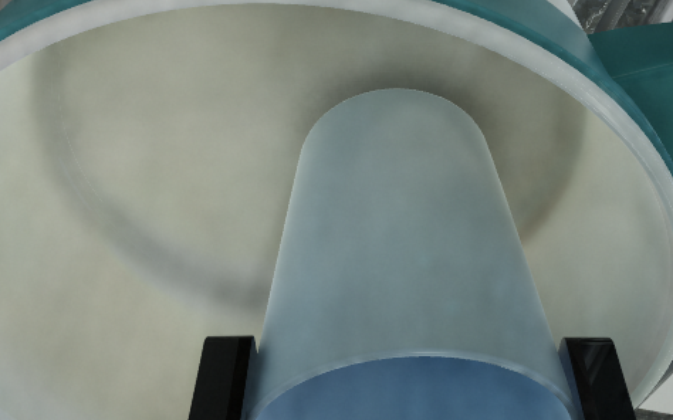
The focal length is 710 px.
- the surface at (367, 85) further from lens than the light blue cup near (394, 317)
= yes
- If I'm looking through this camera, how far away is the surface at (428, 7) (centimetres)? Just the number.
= 7.5
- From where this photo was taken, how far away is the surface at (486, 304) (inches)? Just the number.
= 3.8
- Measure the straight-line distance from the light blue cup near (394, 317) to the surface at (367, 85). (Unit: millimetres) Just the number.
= 70
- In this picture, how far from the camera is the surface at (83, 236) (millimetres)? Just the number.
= 169
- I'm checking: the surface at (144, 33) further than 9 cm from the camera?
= yes
